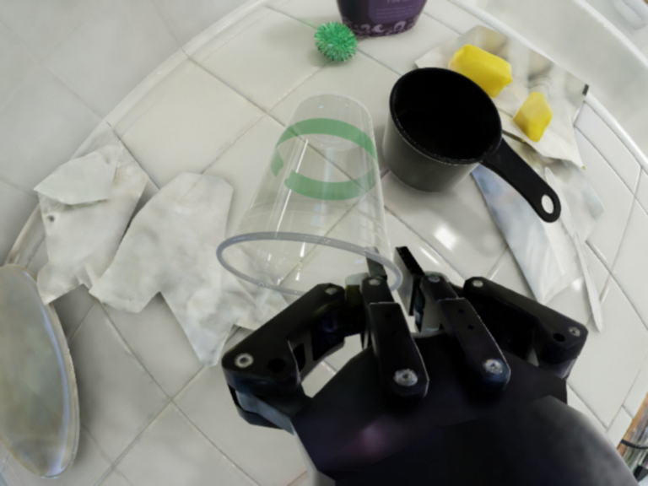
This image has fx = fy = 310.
[INFO] the spot at pixel (494, 178) distance from viewpoint: 8.3 in
[INFO] further back: the clear cup near (306, 198) or the crumpled white tissues near (196, 295): the crumpled white tissues
[INFO] the spot at pixel (448, 154) camera range: 8.9 in
[INFO] farther from camera (the crumpled napkin near (94, 203) vs the green spiky ball near (339, 48)): the green spiky ball
[INFO] the white plastic knife near (593, 299) camera range: 7.7 in
[INFO] the crumpled white tissues near (196, 295) → the green spiky ball near (339, 48) length: 9.3 in
[INFO] larger camera distance the spot at pixel (444, 212) or the spot at pixel (267, 33): the spot at pixel (267, 33)
